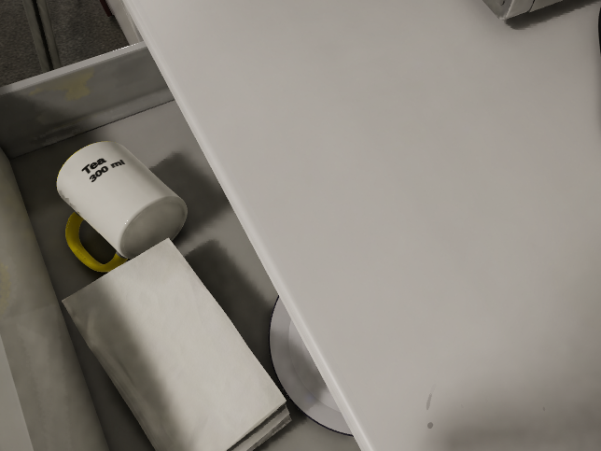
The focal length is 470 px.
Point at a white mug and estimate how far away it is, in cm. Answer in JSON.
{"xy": [113, 197], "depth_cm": 44.3}
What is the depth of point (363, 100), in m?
0.363
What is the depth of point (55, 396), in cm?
37.8
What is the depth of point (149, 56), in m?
0.549
